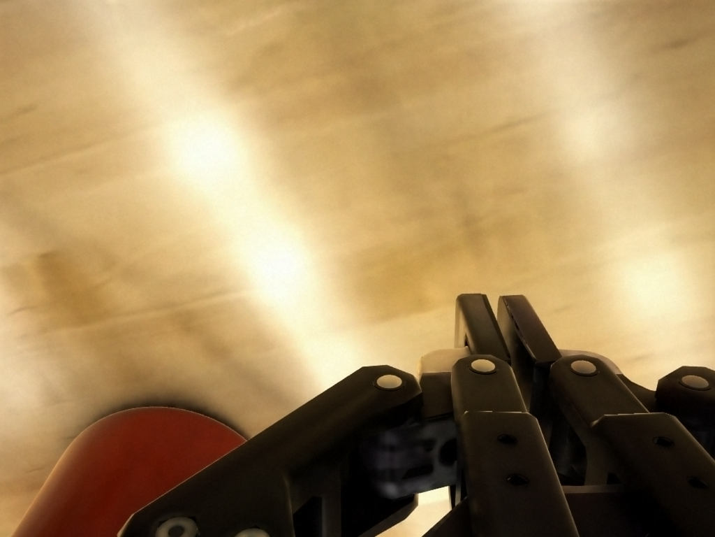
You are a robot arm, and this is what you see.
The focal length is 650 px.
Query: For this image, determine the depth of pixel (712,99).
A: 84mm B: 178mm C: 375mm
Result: B
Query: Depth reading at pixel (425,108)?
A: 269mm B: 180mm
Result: B
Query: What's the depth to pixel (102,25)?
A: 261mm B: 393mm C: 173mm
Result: C
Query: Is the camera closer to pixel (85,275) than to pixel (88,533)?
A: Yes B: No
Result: B
